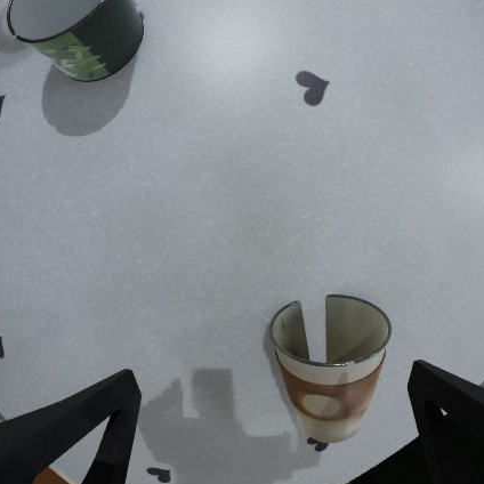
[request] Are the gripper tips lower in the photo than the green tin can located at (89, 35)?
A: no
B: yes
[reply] B
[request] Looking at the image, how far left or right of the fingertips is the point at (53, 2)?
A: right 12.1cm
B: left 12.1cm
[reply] B
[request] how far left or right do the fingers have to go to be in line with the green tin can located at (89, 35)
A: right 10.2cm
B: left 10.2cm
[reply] B
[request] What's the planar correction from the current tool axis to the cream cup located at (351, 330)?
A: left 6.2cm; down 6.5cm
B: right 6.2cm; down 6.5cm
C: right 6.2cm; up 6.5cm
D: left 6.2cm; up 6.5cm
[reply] B
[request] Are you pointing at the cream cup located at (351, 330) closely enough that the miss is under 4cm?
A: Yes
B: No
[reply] B
